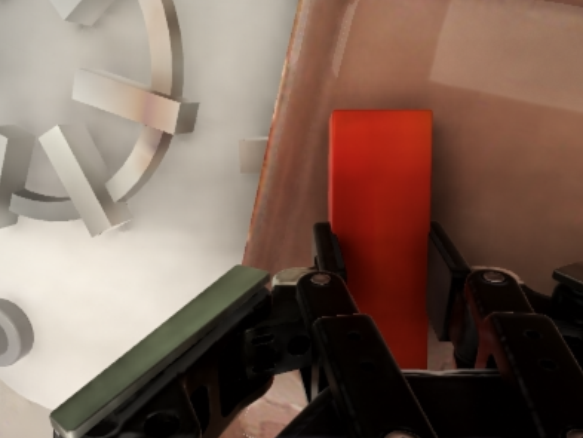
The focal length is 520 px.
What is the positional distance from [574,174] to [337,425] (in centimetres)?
12.2

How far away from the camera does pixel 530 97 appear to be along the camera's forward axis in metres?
0.164

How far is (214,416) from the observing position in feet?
0.349

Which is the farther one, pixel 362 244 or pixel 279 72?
pixel 279 72

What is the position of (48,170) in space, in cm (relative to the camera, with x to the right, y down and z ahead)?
(-11.4, -2.3, 24.1)

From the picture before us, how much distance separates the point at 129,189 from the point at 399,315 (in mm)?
129

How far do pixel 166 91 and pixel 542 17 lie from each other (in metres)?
0.130

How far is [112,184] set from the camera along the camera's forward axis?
0.224 m

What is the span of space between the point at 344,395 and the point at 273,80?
0.485ft

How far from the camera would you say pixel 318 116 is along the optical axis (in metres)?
0.180

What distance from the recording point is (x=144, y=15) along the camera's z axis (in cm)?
20.5

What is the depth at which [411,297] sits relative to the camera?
15.6cm

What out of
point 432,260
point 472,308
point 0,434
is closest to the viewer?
point 472,308

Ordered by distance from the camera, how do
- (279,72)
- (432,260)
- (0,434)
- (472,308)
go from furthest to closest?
(0,434)
(279,72)
(432,260)
(472,308)

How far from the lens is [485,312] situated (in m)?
0.111

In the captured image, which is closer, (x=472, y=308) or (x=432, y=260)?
(x=472, y=308)

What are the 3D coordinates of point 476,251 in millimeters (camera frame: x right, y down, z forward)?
(62, 11, 177)

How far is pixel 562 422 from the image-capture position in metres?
0.075

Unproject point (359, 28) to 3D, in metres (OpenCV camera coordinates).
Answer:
(0.021, -0.059, 0.172)

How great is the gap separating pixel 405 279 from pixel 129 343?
154 millimetres

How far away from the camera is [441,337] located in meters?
0.140

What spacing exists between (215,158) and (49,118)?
3.23 inches
